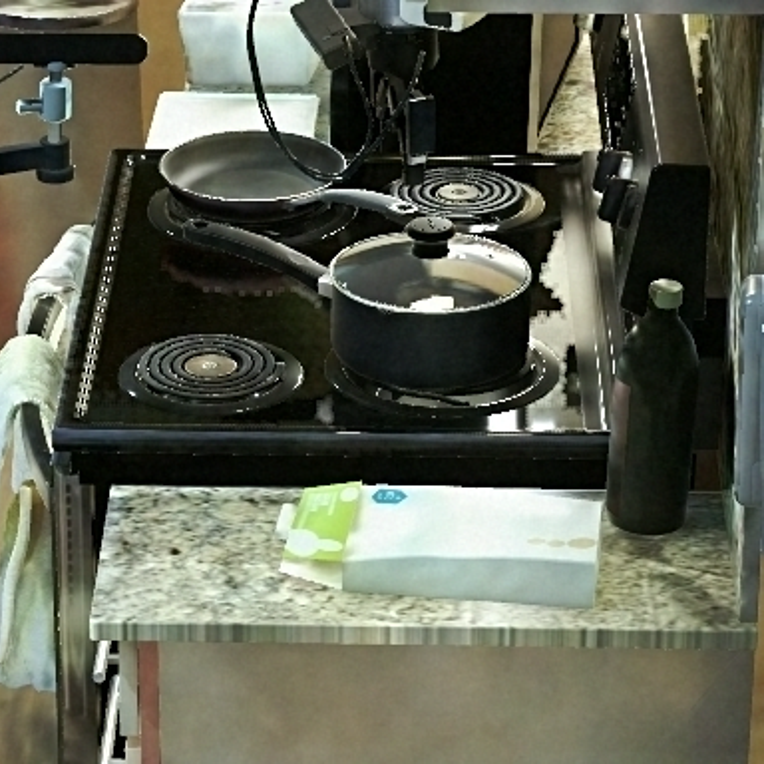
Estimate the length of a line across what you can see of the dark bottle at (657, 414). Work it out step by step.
Real size: about 7.9 cm
Edges: (613, 411), (695, 418)
Size in pixels = sqrt((695 - 613)^2 + (418 - 411)^2) = 82 px
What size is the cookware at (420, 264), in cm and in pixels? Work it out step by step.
Real size: about 20.2 cm
Edges: (330, 264), (527, 264)
Size in pixels = 527 - 330 = 197 px
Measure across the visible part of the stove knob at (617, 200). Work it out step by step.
Real size: about 4.7 cm
Edges: (610, 223), (625, 179)
Size in pixels = sqrt((625 - 610)^2 + (223 - 179)^2) = 46 px
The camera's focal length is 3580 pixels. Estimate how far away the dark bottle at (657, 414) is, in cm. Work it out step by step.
Distance from the camera = focal length * real size / size in pixels = 3580 * 7.9 / 82 = 344.9 cm
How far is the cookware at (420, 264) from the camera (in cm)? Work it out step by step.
Distance from the camera = focal length * real size / size in pixels = 3580 * 20.2 / 197 = 367.1 cm
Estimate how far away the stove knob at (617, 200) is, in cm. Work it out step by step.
Distance from the camera = focal length * real size / size in pixels = 3580 * 4.7 / 46 = 365.8 cm
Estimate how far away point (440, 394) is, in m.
3.616
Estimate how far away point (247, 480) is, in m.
3.578
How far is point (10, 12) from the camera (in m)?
5.426
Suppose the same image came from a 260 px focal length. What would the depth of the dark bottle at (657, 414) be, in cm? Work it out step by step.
Distance from the camera = focal length * real size / size in pixels = 260 * 7.9 / 82 = 25.0 cm
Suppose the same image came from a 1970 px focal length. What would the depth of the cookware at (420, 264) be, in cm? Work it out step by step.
Distance from the camera = focal length * real size / size in pixels = 1970 * 20.2 / 197 = 202.0 cm
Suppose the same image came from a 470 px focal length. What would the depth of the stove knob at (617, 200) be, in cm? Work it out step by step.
Distance from the camera = focal length * real size / size in pixels = 470 * 4.7 / 46 = 48.0 cm
